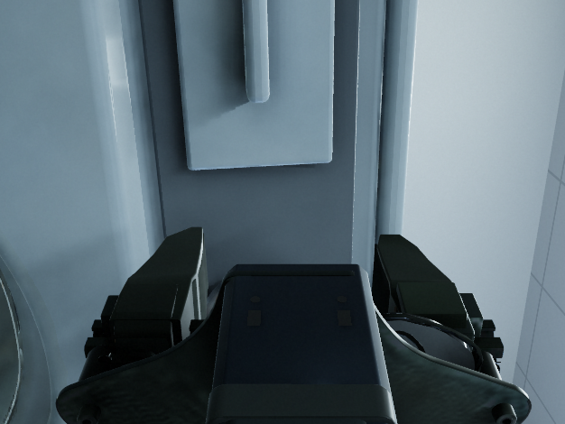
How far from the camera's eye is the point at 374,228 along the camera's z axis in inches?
10.07

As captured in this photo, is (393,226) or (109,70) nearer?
(109,70)

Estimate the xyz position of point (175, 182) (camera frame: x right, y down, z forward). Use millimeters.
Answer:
(-37, -10, 235)

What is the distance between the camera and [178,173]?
23.4 cm

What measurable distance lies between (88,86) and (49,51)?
0.014 meters

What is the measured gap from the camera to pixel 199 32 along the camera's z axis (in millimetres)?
210

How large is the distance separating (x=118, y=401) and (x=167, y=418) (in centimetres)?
1.1

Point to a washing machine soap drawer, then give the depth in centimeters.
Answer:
(283, 35), 21.3 centimeters

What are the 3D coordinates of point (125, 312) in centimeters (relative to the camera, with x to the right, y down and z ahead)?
(-3.6, 2.3, 15.7)

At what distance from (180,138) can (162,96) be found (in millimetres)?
15

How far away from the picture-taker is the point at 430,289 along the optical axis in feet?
0.541

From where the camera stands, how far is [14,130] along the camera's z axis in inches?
8.15

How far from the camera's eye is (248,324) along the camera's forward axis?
0.390 ft

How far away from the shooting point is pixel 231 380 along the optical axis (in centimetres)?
10.7

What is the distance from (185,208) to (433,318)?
111mm

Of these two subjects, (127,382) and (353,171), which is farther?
(353,171)

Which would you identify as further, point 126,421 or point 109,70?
point 109,70

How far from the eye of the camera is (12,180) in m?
0.214
